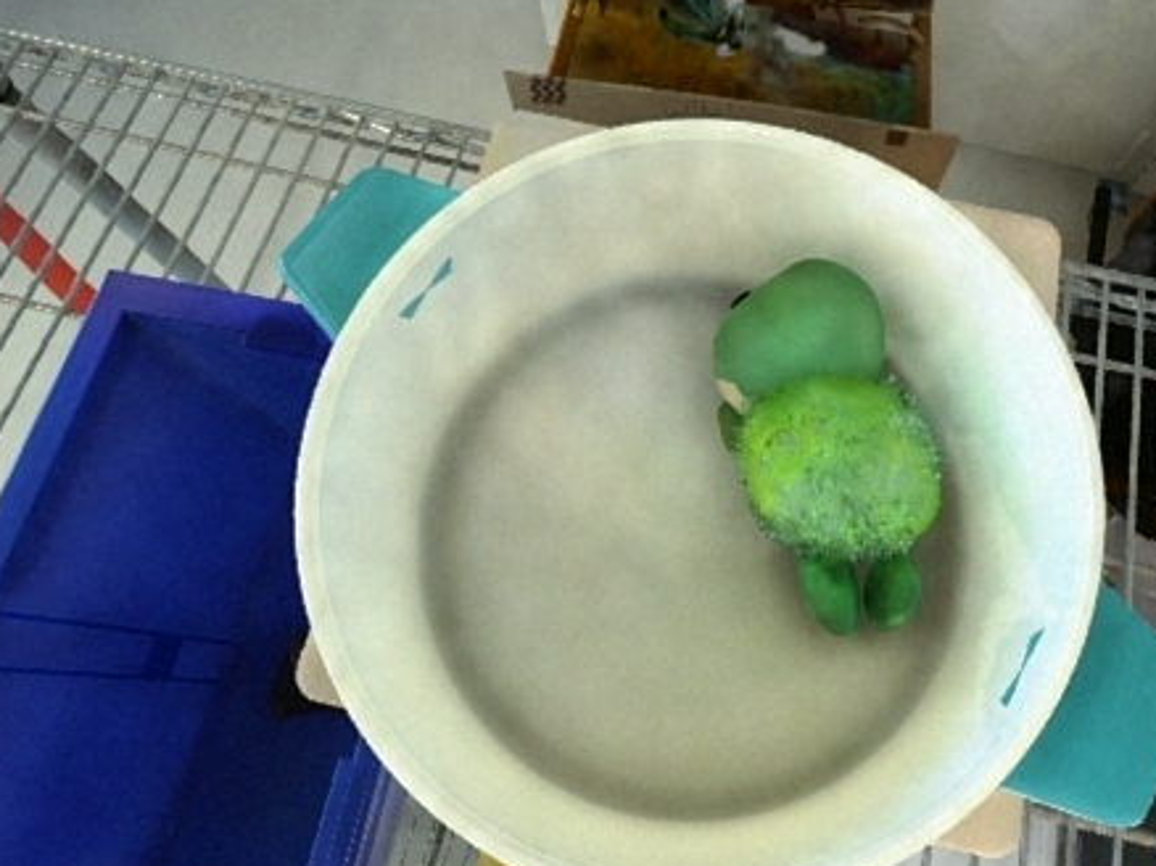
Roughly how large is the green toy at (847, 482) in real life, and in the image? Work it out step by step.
Real size ≈ 7.5 cm
Edge pixels: (760, 285), (908, 620)
Apparent size = √((908 − 760)² + (620 − 285)²) = 366 px
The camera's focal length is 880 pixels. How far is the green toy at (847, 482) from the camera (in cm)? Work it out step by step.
Distance = focal length × real size / apparent size = 880 × 7.5 / 366 = 18.0 cm
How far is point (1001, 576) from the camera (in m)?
0.165
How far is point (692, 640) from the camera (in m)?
0.182
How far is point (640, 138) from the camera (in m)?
0.159
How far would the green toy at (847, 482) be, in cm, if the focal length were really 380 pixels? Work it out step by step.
Distance = focal length × real size / apparent size = 380 × 7.5 / 366 = 7.8 cm
